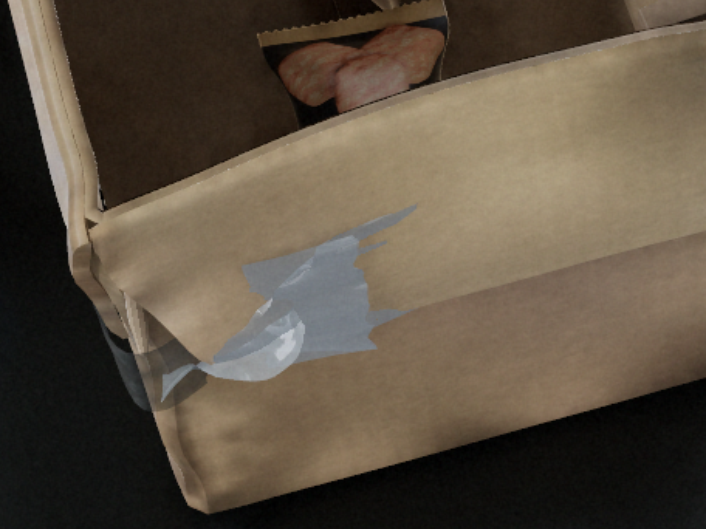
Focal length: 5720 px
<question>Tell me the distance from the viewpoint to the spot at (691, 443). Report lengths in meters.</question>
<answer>roughly 1.64 m</answer>
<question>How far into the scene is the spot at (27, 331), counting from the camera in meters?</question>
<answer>roughly 1.66 m</answer>
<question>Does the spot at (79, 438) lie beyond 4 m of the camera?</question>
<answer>no</answer>
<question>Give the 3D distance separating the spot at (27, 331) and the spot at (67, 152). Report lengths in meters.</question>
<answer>roughly 0.19 m</answer>
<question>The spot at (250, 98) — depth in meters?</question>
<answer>roughly 1.69 m</answer>
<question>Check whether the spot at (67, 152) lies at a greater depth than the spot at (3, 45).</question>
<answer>no</answer>
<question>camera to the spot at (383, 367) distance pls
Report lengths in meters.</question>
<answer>roughly 1.59 m</answer>
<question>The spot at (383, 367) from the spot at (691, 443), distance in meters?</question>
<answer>roughly 0.10 m</answer>
